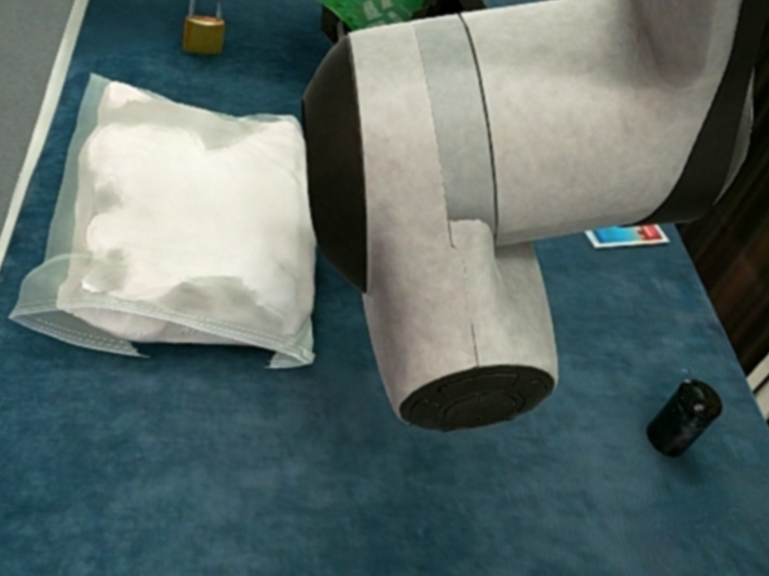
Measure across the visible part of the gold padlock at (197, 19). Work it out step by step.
Physical size ~ 3.5 cm
Edges: (184, 19), (221, 19)
Size in the image = 221 - 184 = 37 px
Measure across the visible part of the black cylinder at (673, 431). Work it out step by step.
Physical size ~ 3.4 cm
Edges: (655, 416), (690, 445)
Size in the image = sqrt((690 - 655)**2 + (445 - 416)**2) = 45 px
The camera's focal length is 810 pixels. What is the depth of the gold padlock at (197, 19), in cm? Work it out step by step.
Depth = focal length * physical size / size in the image = 810 * 3.5 / 37 = 76.6 cm
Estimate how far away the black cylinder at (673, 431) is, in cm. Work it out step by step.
Depth = focal length * physical size / size in the image = 810 * 3.4 / 45 = 61.2 cm
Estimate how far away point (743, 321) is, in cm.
98.4
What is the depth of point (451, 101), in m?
0.292
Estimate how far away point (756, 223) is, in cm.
96.5
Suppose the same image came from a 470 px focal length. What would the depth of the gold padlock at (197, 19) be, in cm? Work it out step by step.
Depth = focal length * physical size / size in the image = 470 * 3.5 / 37 = 44.5 cm
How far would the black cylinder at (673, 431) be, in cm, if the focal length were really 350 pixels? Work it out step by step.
Depth = focal length * physical size / size in the image = 350 * 3.4 / 45 = 26.4 cm
